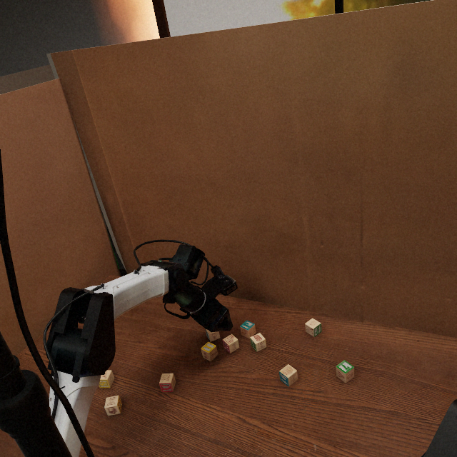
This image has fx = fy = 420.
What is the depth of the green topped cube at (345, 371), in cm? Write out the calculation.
Actual size ≈ 4.6 cm
Opposite edges: (337, 364), (353, 377)
Apparent size = sqrt((353 - 337)^2 + (377 - 364)^2) = 21 px
Depth = focal length * actual size / apparent size = 420 * 4.6 / 21 = 92.0 cm
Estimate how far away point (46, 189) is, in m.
1.263
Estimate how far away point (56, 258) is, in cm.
132.3
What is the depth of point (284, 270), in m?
1.175
